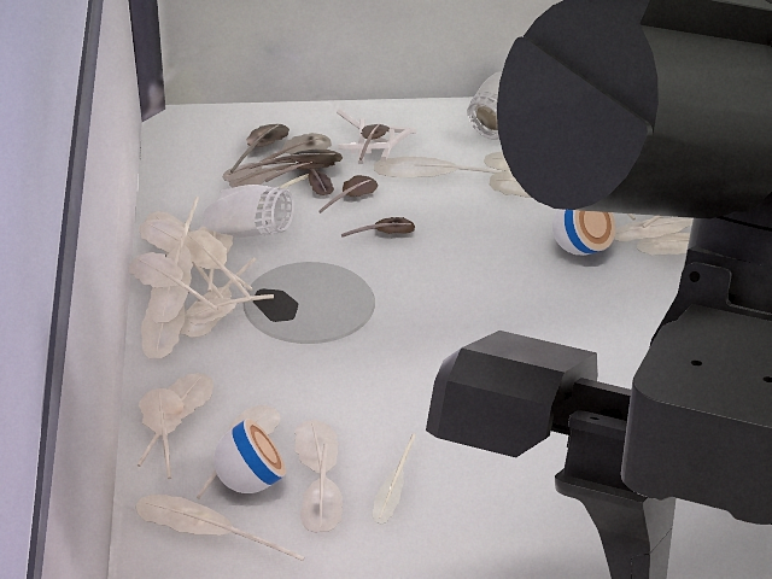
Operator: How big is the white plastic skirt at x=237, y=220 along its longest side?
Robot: Taking its longest dimension, the white plastic skirt at x=237, y=220 measures about 1.6 inches.
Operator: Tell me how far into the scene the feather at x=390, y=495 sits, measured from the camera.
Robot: The feather at x=390, y=495 appears at a camera distance of 29.6 inches.
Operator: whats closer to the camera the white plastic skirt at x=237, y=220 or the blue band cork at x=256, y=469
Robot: Between the white plastic skirt at x=237, y=220 and the blue band cork at x=256, y=469, the one that comes first in depth is the blue band cork.
